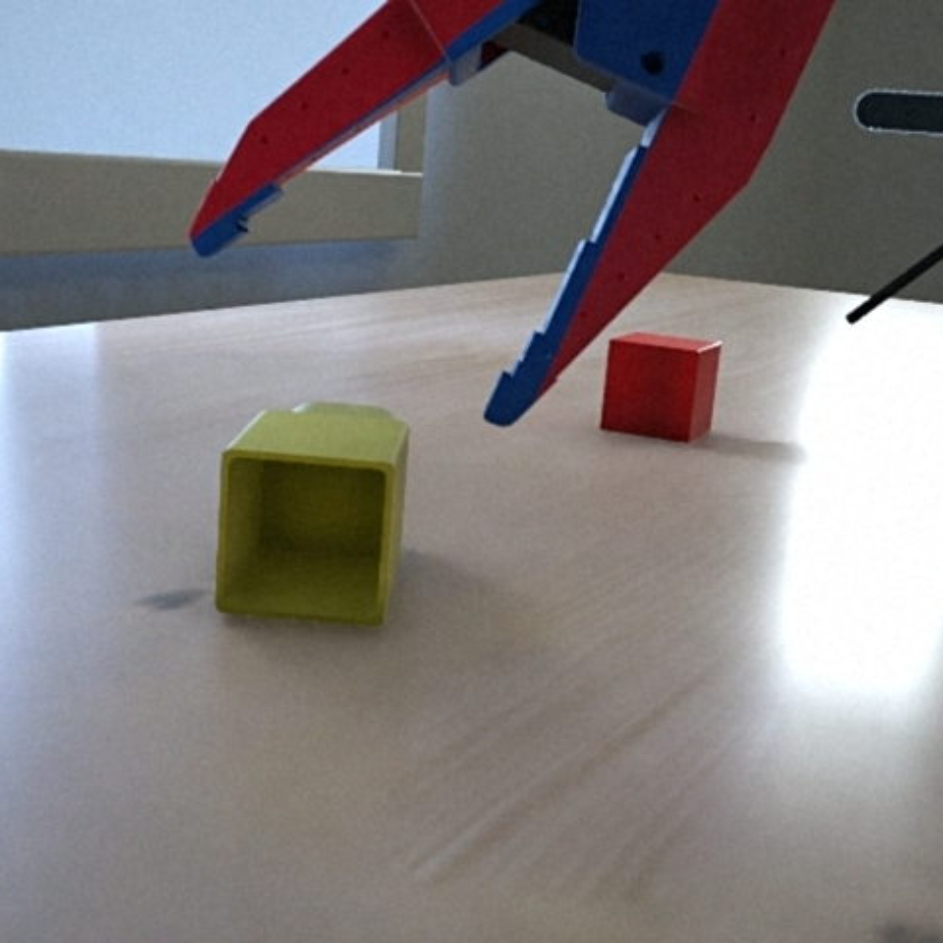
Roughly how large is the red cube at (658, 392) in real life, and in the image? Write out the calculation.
Real size ≈ 3.5 cm
Endpoints: (653, 437), (665, 335)
Apparent size = √((665 - 653)² + (437 - 335)²) = 103 px
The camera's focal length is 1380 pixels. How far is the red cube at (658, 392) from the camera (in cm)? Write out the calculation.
Distance from the camera = focal length · real size / apparent size = 1380 · 3.5 / 103 = 46.9 cm
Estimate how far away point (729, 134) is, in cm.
25.2
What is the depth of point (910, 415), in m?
0.545
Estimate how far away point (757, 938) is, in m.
0.160
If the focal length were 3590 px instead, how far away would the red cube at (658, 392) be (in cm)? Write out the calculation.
Distance from the camera = focal length · real size / apparent size = 3590 · 3.5 / 103 = 122.0 cm
